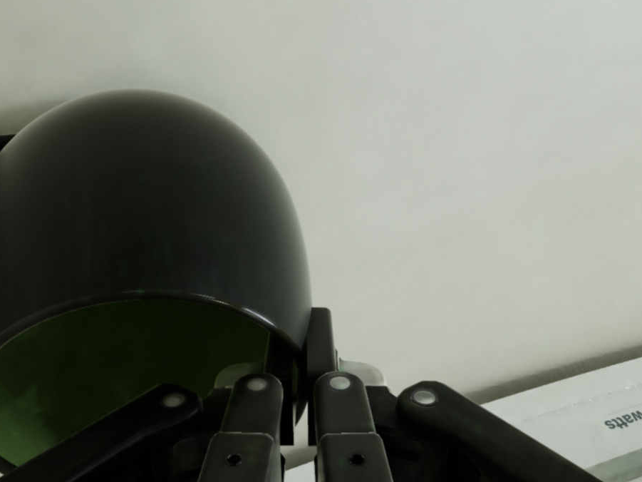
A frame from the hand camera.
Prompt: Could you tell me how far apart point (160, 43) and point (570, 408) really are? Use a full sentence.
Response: Going straight from point (160, 43) to point (570, 408) covers 31.6 centimetres.

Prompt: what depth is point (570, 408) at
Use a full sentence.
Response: The camera sees point (570, 408) at a depth of 39.2 centimetres.

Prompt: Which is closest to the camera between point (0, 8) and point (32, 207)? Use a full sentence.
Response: Checking point (0, 8) against point (32, 207), the one with less depth is point (32, 207).

